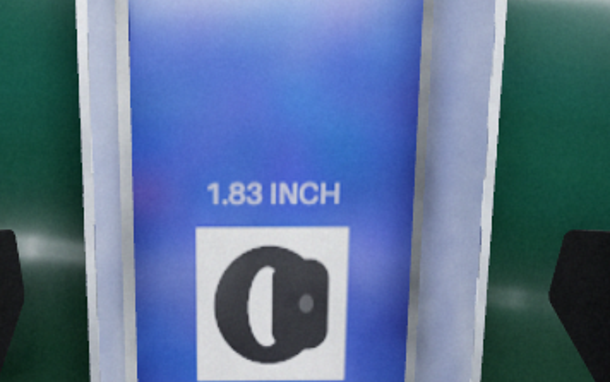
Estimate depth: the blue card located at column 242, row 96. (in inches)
The depth is 4.3 in.
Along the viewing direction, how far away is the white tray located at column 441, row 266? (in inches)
4.4 in from the camera.
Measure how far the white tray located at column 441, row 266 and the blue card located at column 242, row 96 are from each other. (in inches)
Somewhere around 2.1 in.
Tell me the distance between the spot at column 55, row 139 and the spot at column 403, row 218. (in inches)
That's roughly 3.0 in.
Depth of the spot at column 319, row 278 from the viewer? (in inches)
It's 4.6 in away.
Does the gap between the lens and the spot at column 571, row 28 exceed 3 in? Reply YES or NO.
YES.
